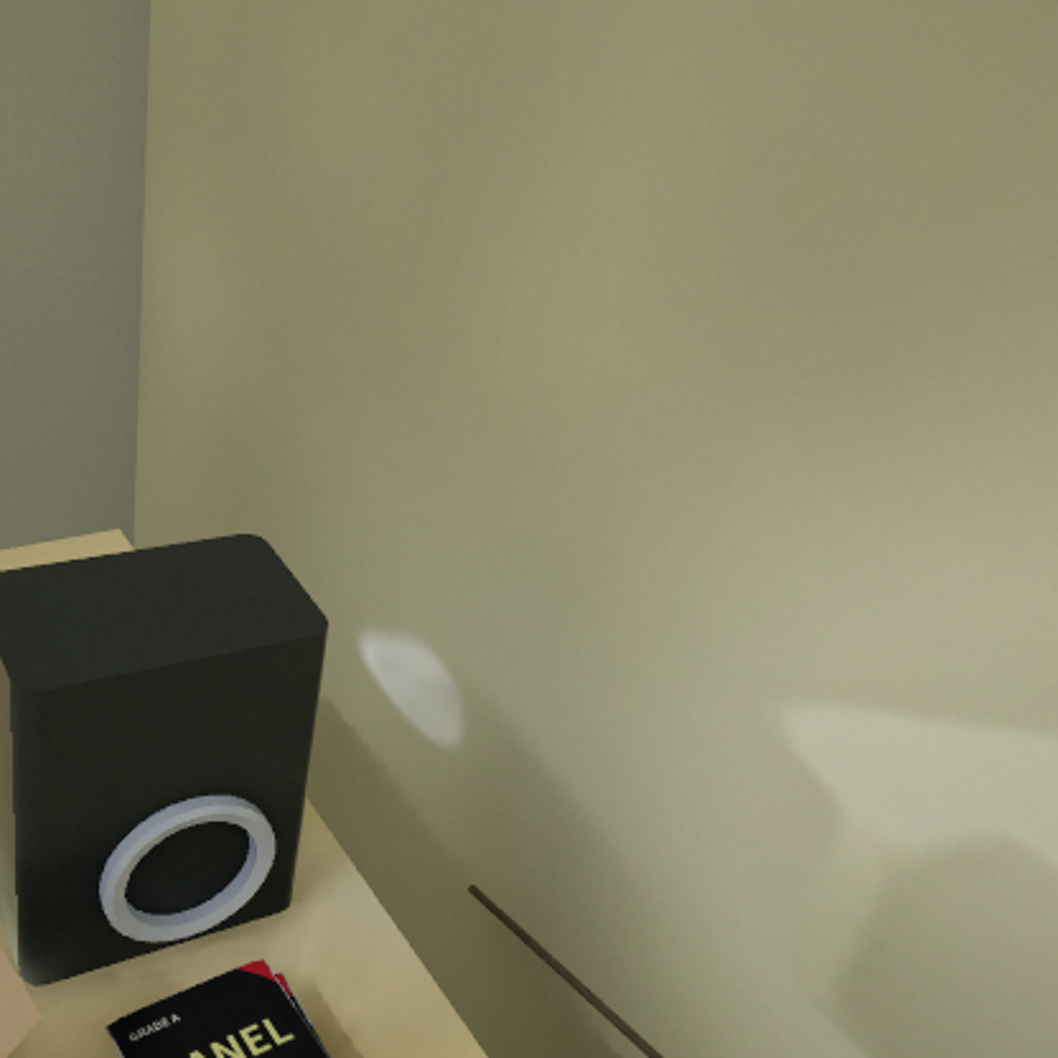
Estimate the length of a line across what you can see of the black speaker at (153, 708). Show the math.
Real size: about 21.7 cm
Endpoints: (146, 549), (166, 948)
Apparent size = sqrt((166 - 146)^2 + (948 - 549)^2) = 400 px
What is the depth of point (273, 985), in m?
0.629
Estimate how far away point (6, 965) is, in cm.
52.6
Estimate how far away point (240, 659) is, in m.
0.602
